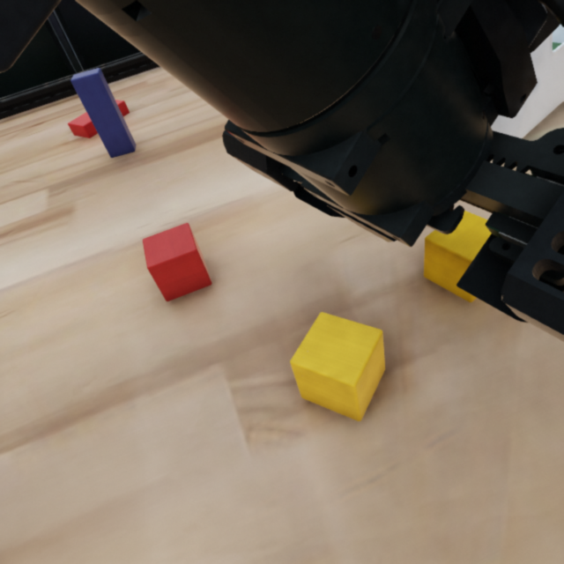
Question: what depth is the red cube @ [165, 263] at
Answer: 25.2cm

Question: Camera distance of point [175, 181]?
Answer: 37.5cm

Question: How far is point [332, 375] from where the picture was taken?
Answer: 17.6cm

